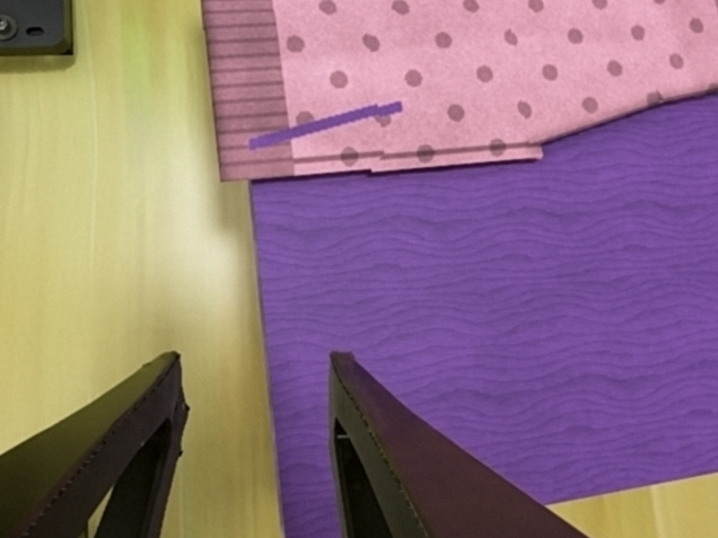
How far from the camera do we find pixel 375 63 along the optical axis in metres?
0.188

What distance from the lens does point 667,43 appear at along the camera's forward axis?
239 millimetres

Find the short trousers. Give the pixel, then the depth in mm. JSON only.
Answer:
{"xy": [482, 33], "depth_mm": 206}

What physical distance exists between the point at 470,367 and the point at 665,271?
0.376ft

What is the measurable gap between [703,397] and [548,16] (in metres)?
0.199

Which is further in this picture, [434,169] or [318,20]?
[434,169]

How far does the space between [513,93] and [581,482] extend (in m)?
0.181

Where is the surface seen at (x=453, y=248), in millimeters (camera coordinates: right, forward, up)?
(40, 207, 11)

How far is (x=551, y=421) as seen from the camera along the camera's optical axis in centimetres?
22.0

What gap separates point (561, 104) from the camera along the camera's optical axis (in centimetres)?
21.8

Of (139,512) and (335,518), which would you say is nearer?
(139,512)

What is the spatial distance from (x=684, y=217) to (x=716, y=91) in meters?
0.071

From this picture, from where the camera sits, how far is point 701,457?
0.799 ft

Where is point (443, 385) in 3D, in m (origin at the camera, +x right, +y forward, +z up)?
(0.033, 0.204, -0.049)

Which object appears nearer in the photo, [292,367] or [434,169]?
[292,367]

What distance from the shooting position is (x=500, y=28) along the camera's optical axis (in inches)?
8.22

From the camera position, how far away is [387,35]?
0.190 meters

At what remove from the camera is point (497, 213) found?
0.706 ft
